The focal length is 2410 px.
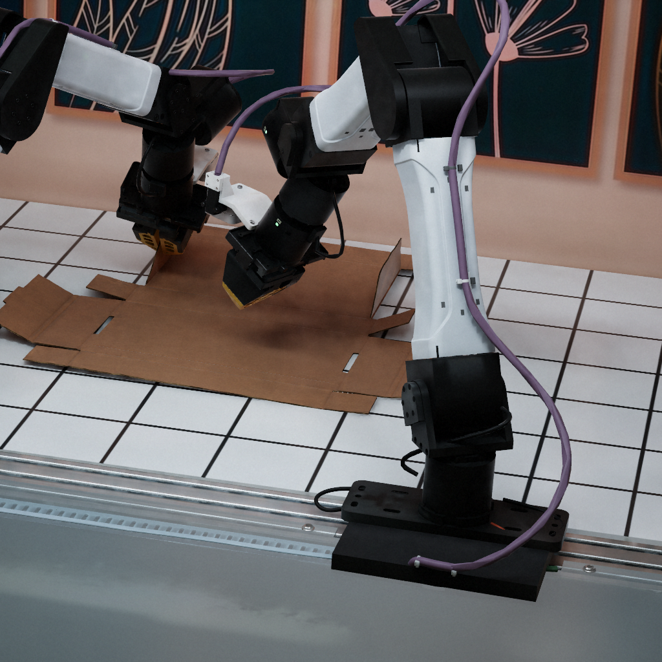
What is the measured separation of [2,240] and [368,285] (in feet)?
1.45

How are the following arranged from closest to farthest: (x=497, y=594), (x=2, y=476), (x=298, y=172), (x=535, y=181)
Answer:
(x=497, y=594)
(x=2, y=476)
(x=298, y=172)
(x=535, y=181)

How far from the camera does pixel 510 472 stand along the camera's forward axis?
2.32 meters

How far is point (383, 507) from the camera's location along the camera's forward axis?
7.121ft

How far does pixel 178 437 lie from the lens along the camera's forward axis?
234.8cm

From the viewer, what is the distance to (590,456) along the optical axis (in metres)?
2.36

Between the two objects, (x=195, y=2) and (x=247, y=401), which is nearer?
(x=247, y=401)

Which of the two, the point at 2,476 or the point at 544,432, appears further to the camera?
the point at 544,432

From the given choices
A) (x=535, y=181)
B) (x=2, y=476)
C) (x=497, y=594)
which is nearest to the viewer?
(x=497, y=594)

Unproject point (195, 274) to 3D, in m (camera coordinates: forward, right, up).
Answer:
(2.750, -0.155, 0.065)

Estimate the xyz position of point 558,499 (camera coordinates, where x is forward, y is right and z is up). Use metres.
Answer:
(2.066, 0.195, -0.144)

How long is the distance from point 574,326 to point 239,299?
404 millimetres

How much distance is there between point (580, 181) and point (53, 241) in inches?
24.76

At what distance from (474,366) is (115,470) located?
374 millimetres

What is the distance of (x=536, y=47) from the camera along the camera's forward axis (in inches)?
111.02

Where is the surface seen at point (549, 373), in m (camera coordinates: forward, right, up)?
(2.553, 0.232, -0.045)

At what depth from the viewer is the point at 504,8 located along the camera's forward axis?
211.7 cm

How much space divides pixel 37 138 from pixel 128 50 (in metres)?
0.17

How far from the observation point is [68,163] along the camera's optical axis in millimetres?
2992

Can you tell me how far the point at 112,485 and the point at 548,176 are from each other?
2.785 feet

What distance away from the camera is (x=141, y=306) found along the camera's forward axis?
2.65m

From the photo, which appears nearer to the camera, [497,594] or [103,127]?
[497,594]

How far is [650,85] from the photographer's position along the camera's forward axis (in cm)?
280.8
